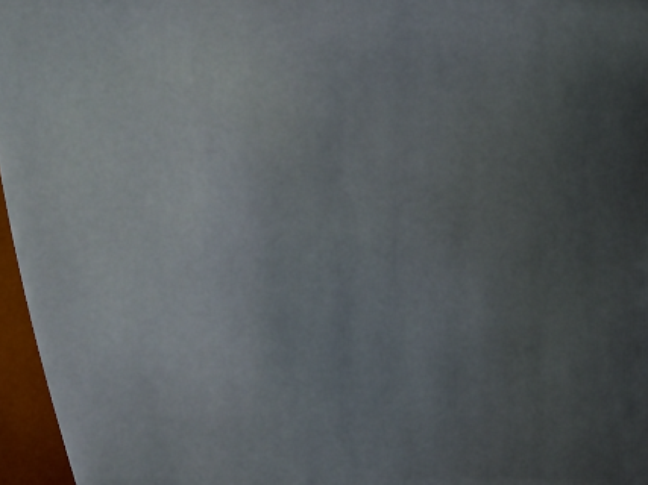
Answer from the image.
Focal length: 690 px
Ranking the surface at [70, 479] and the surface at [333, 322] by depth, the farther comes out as the surface at [70, 479].
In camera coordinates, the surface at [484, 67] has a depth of 0.035 meters.
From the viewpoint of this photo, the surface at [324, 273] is 0.039 meters away.
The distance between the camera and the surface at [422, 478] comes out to 0.040 meters.
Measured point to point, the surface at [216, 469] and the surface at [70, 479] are 0.242 meters apart.
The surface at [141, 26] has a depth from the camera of 0.042 meters.
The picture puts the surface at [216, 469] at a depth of 0.046 meters.
